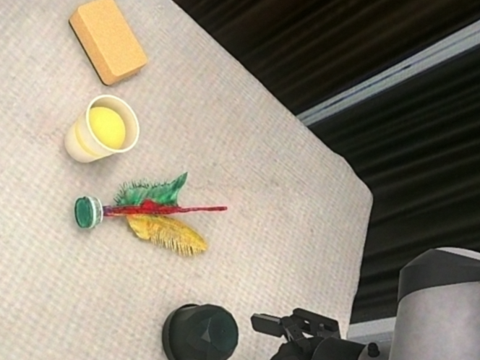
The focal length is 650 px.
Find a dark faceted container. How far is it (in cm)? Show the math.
Position in the image: (190, 341)
Edge pixels: (169, 344), (237, 327)
Apparent span = sqrt((237 - 169)^2 + (344 - 327)^2) = 70 px
True span: about 8.3 cm
Depth = focal length * true span / apparent span = 650 * 8.3 / 70 = 77.1 cm
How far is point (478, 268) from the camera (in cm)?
49.4
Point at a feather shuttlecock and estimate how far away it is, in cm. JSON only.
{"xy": [176, 229], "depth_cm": 85.0}
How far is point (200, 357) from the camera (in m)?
0.747
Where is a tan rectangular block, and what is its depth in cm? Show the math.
Position in the image: (100, 15)
Edge pixels: (87, 2), (128, 76)
Apparent span = sqrt((128 - 87)^2 + (76 - 2)^2) = 85 px
True span: about 11.1 cm
Depth = focal length * true span / apparent span = 650 * 11.1 / 85 = 84.9 cm
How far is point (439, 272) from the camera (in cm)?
51.5
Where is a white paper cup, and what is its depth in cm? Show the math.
Position in the image: (121, 110)
Edge pixels: (78, 130), (137, 118)
Apparent span = sqrt((137 - 78)^2 + (130 - 118)^2) = 60 px
True span: about 7.2 cm
Depth = focal length * true span / apparent span = 650 * 7.2 / 60 = 78.0 cm
